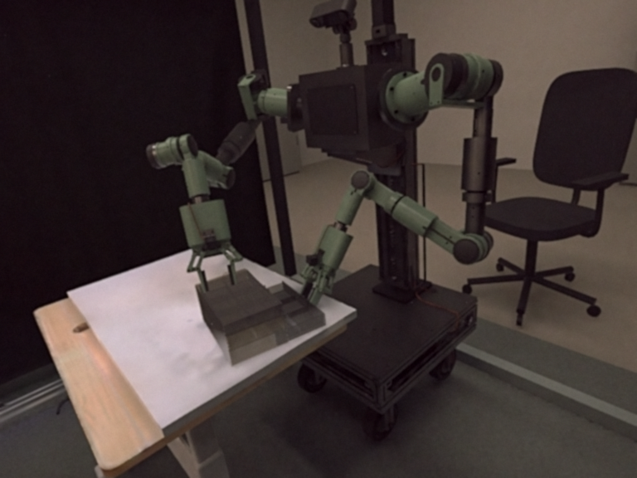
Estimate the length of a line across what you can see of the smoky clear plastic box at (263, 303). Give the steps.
Real size ≈ 24.4 cm
Edge pixels: (208, 327), (296, 290)
Size in pixels = √((296 − 208)² + (327 − 290)²) = 95 px
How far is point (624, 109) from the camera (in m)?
1.74
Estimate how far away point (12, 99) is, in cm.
157.5
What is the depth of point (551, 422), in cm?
137.3
